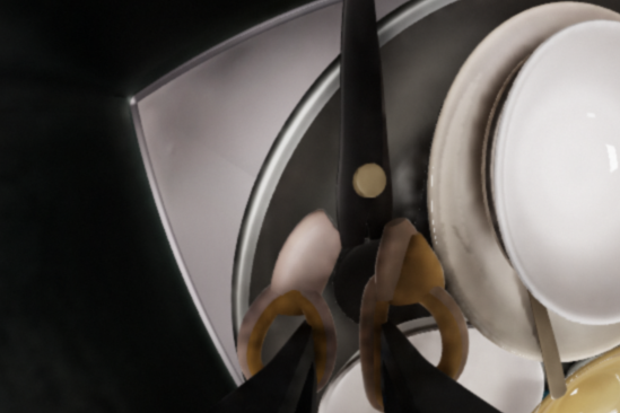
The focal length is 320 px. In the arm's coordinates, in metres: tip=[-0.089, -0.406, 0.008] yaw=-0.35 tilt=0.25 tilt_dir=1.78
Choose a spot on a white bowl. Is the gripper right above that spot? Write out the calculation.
White bowl: pixel (588, 226)
Going straight down, the gripper lands at: (362, 267)
Gap right in the picture ≈ 0.114 m
Gap up in the picture ≈ 0.026 m
Picture right, in the arm's axes = (cos(yaw), sin(yaw)) = (cos(-0.35), sin(-0.35)) = (0.939, -0.343)
Picture up, in the arm's axes = (-sin(yaw), cos(yaw)) = (0.343, 0.939)
Move = gap right × picture right + gap up × picture up = 0.114 × (0.939, -0.343) + 0.026 × (0.343, 0.939) = (0.116, -0.015) m
Target = tip + move = (-0.089, -0.406) + (0.116, -0.015) = (0.027, -0.421) m
Distance to move = √(0.116² + (-0.015)²) = 0.117 m
Lined up (within 0.02 m)? 0.117 ≥ 0.02, so no
